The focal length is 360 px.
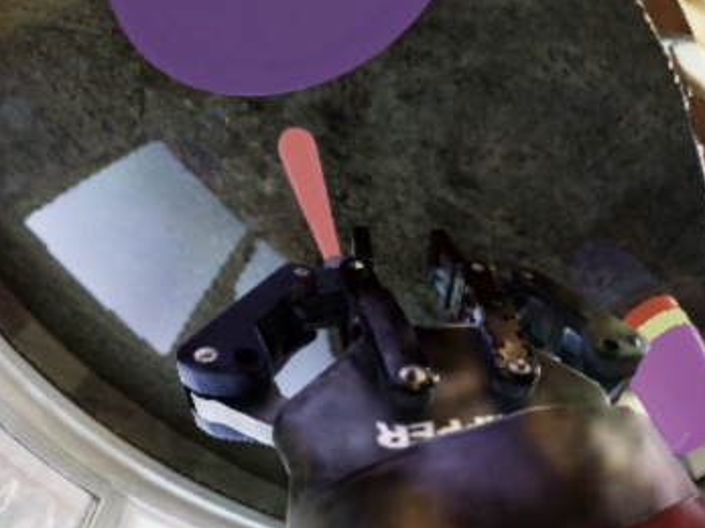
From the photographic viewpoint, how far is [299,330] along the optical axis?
0.419 feet

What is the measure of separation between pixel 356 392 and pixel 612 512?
5.8 cm

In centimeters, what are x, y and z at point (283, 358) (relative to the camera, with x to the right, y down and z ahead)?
(-2.2, 3.1, 11.3)

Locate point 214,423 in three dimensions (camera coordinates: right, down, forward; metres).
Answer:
(-0.035, 0.042, 0.084)

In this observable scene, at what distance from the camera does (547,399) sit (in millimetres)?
74

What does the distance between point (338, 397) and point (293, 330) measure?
0.180ft

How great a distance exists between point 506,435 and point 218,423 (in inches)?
2.85

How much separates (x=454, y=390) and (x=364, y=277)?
0.169 ft

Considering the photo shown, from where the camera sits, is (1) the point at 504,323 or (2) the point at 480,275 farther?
(2) the point at 480,275

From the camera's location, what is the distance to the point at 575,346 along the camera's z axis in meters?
0.11

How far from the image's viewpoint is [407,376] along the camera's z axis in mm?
73

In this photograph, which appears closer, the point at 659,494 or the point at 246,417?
the point at 659,494

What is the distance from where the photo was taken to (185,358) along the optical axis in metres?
0.08

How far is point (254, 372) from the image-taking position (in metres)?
0.08

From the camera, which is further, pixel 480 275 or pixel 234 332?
pixel 480 275

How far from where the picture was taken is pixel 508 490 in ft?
0.11

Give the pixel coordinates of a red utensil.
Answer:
[291, 149]

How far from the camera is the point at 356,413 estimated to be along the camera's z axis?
0.07m
